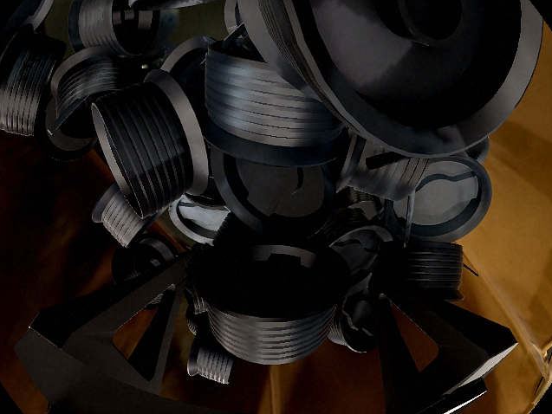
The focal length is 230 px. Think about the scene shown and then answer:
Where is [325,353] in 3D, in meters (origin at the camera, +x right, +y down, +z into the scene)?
(0.069, 0.206, 0.265)

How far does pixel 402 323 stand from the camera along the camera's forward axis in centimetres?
25.5

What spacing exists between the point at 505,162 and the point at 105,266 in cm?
42.1

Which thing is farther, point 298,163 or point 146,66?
point 146,66

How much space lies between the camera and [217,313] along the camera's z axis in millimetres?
85

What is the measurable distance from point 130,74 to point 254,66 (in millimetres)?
114

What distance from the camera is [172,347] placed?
20.8 cm

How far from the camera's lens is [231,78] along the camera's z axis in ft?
0.211

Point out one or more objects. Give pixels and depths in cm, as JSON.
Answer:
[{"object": "round cap", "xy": [238, 283], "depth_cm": 11.4}]

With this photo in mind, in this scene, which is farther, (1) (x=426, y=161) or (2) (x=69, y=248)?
(2) (x=69, y=248)

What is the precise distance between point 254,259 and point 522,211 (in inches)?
10.21

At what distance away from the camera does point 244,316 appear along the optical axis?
71 mm

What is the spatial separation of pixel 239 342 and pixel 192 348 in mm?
104

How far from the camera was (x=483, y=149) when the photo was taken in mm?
126

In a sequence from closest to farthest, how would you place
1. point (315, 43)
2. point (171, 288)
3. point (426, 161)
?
point (315, 43)
point (426, 161)
point (171, 288)

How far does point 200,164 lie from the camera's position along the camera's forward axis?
9.7cm

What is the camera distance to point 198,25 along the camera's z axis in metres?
0.139

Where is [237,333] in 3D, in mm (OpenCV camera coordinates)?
(-15, 51, 80)
